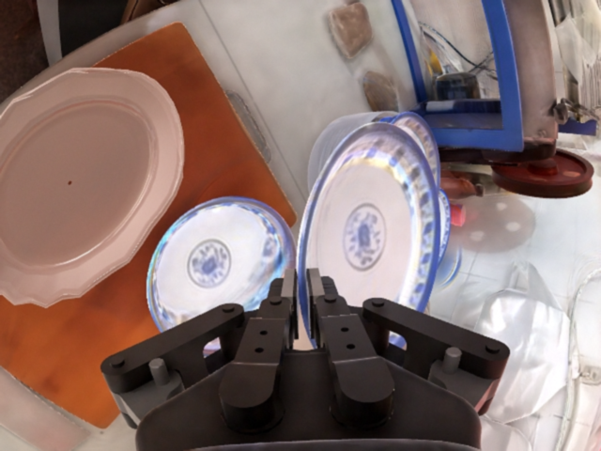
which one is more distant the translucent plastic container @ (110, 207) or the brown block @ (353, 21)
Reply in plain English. I think the brown block.
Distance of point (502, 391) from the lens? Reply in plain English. Roughly 292 mm from the viewpoint.
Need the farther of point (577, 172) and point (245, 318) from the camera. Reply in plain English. Point (577, 172), it's more distant.
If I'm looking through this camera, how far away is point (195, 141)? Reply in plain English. 290 mm.
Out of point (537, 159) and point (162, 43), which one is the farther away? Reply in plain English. Point (537, 159) is farther.
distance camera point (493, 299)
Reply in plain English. That's 378 mm.
